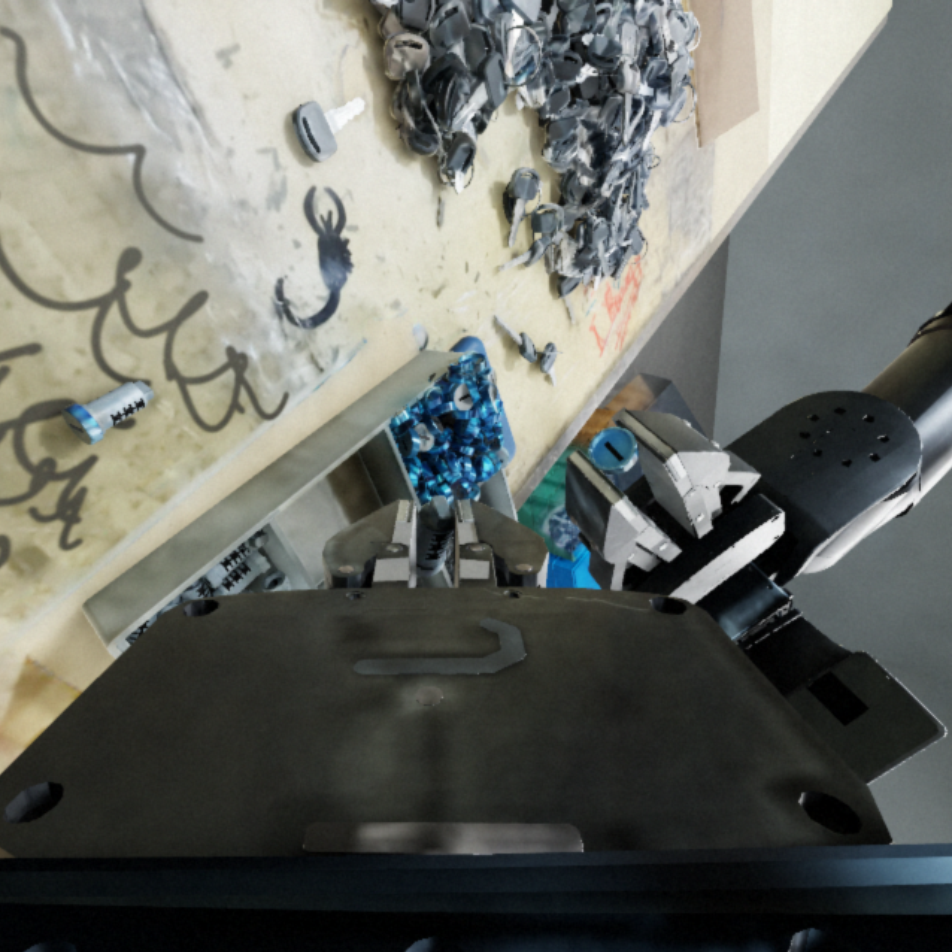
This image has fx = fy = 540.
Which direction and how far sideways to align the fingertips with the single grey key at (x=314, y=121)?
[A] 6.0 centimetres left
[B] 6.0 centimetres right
[A] 6.0 centimetres left
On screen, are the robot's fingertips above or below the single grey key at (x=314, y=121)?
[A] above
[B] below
[B] below
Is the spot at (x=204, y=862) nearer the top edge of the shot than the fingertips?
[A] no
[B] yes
[A] no
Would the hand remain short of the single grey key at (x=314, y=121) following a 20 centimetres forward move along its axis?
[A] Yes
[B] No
[B] No
